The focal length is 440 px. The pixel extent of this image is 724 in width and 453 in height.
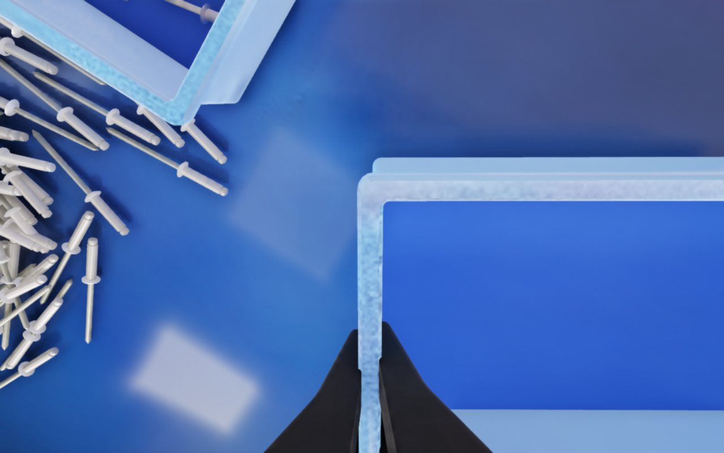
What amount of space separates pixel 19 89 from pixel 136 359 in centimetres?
10.7

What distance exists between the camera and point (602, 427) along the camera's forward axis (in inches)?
5.60

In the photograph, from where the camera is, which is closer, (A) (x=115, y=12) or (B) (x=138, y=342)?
(A) (x=115, y=12)

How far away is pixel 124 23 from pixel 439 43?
0.335ft

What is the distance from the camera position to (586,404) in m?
0.149

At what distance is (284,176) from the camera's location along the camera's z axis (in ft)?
0.511

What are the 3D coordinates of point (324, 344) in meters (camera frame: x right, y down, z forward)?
(-0.015, 0.047, 0.175)

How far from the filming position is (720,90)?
0.147 meters

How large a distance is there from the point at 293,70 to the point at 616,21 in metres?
0.106

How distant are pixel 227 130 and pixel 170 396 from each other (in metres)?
0.113

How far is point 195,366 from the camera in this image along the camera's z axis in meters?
0.177

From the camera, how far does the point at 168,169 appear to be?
0.509 ft

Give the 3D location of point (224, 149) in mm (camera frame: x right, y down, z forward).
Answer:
(-48, -27, 153)

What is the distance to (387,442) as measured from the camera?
7.4cm

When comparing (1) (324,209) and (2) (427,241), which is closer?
(2) (427,241)

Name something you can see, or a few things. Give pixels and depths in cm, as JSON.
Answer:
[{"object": "white rivet", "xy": [39, 195], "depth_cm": 15.2}]

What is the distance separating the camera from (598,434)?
0.139 metres
